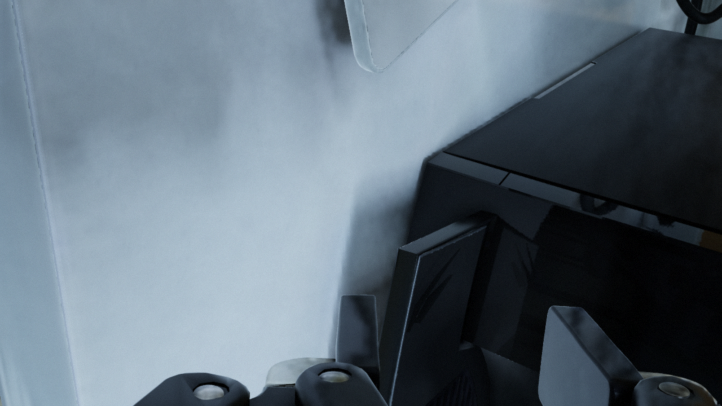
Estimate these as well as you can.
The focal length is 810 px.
In camera coordinates, the black cable near (686, 7) has a depth of 0.553 meters.
The camera sees the spot at pixel (574, 129) at a depth of 0.385 meters.
From the viewpoint of this photo, the spot at pixel (457, 346) is 0.333 meters away.
A straight line from the black cable near (686, 7) to the spot at pixel (457, 346) would be 0.346 meters long.
The distance from the camera to the spot at pixel (656, 197) is 0.321 meters.
Measured from the camera, the spot at pixel (624, 60) is 0.488 meters away.
Relative to the camera, the spot at pixel (537, 281) sits at a depth of 0.321 meters.
